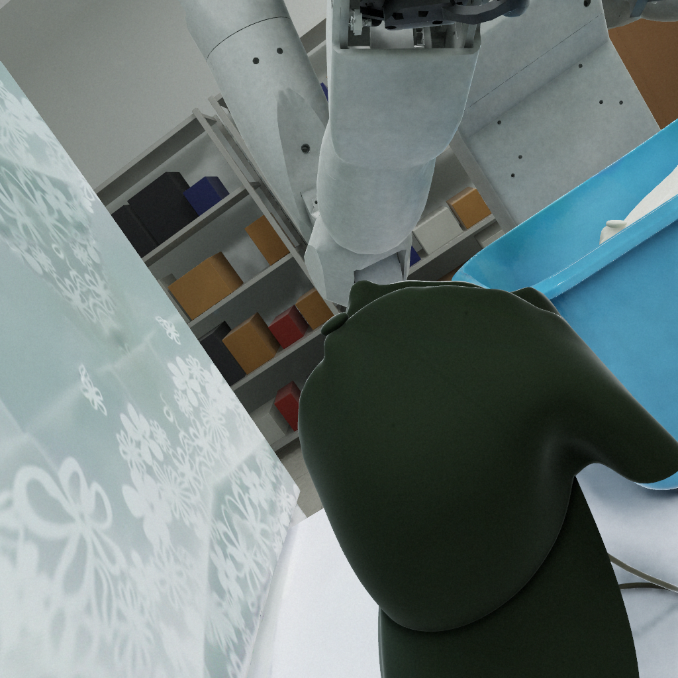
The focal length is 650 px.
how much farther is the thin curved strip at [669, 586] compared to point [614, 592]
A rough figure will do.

4 inches

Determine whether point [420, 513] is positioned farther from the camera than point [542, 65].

no

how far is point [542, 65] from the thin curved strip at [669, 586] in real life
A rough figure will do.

21 inches

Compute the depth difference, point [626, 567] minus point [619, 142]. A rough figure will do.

-15 inches

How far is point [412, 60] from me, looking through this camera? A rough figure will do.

16 inches

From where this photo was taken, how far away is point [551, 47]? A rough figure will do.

27 inches

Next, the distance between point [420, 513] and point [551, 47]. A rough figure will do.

24 inches

